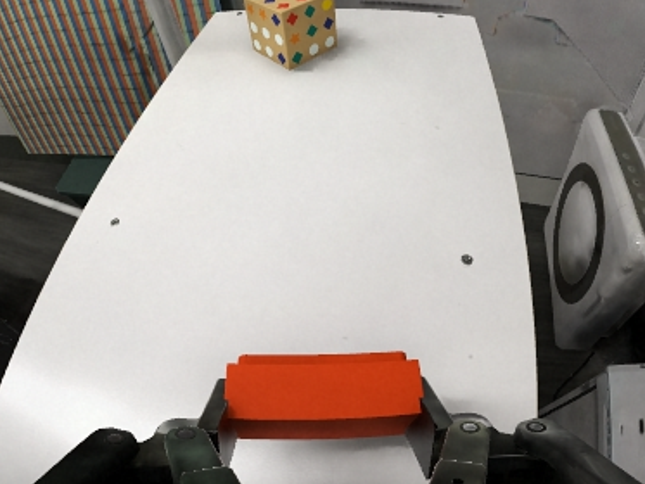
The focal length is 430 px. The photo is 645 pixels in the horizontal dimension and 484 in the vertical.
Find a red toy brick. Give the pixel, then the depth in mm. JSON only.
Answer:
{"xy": [348, 396], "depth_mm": 130}

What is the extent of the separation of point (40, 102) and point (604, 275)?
5.188 ft

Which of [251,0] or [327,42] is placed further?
[327,42]

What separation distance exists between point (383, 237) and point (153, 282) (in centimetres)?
13.7

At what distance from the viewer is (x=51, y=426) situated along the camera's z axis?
0.185 metres

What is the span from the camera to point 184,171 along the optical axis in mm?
285

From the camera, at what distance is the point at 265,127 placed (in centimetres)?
30.5

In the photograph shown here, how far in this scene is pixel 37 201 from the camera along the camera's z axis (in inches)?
54.96

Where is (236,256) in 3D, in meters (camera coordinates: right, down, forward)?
(-0.050, 0.009, 0.243)

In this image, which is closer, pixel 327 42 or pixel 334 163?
pixel 334 163

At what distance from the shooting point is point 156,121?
32.1 centimetres

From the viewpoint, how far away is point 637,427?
1.680 feet

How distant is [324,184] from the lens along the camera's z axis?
26.9 centimetres

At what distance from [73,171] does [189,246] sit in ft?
4.107

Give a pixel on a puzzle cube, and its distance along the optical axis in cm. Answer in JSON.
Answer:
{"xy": [296, 19], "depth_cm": 31.2}

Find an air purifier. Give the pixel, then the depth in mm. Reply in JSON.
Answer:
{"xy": [621, 204], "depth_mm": 684}

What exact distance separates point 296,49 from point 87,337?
0.900ft

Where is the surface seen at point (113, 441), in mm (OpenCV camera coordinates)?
(-52, 52, 92)

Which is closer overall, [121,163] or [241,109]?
[121,163]

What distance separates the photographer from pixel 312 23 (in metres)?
0.325
